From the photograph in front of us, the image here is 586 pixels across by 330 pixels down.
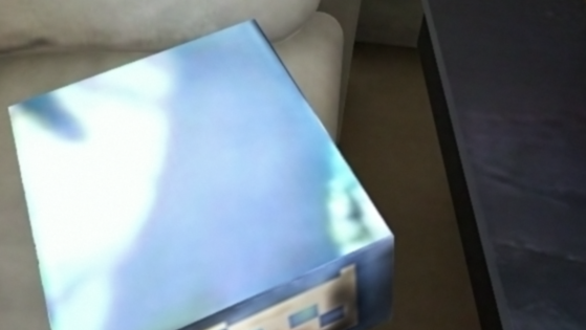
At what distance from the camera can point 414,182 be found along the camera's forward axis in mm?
1213

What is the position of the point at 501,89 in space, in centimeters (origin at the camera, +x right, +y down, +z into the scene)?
(22.9, -8.3, 78.6)

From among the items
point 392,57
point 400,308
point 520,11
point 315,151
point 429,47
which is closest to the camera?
point 315,151

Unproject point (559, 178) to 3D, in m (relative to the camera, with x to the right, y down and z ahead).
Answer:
(0.263, 0.013, 0.707)

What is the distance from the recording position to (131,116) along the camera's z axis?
0.655 meters

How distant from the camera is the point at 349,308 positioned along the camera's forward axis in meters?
0.589

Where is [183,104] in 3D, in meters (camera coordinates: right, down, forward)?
(-0.100, -0.056, 0.660)

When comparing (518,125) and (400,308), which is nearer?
(518,125)

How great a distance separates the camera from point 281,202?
57.3cm

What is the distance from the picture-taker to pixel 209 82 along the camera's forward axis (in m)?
0.678

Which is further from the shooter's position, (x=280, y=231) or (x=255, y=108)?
(x=255, y=108)

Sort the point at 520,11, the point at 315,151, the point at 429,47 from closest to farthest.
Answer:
the point at 315,151
the point at 520,11
the point at 429,47

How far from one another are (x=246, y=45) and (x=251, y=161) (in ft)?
0.509

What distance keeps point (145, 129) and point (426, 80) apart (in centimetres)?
46.2

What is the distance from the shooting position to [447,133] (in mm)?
869

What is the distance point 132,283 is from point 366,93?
2.889 ft

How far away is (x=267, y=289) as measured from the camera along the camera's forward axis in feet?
1.710

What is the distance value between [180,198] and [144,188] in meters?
0.035

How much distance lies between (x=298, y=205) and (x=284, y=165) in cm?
4.6

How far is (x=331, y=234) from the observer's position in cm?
54.9

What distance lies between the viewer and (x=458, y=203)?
0.820 metres

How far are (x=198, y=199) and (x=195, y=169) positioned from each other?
0.111 feet

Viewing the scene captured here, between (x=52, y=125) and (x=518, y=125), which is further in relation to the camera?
(x=518, y=125)
